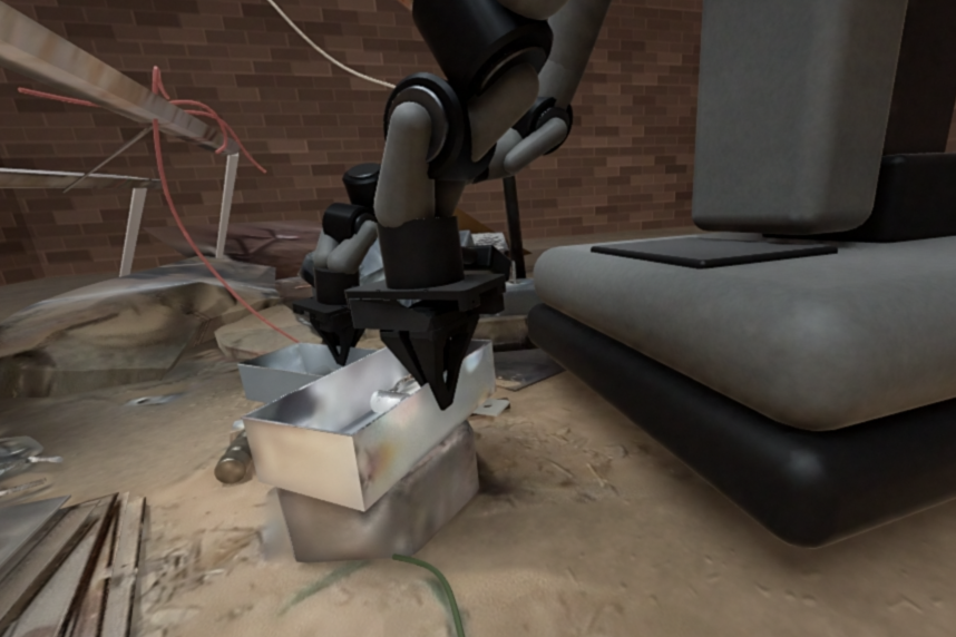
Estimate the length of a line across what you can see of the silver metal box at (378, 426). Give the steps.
Actual size ≈ 20.2 cm
Edges: (261, 483), (494, 371)
Size in the image = √((494 - 261)² + (483 - 371)²) = 259 px
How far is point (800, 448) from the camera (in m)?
0.247
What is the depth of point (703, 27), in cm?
46.7
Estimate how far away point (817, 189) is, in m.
0.382
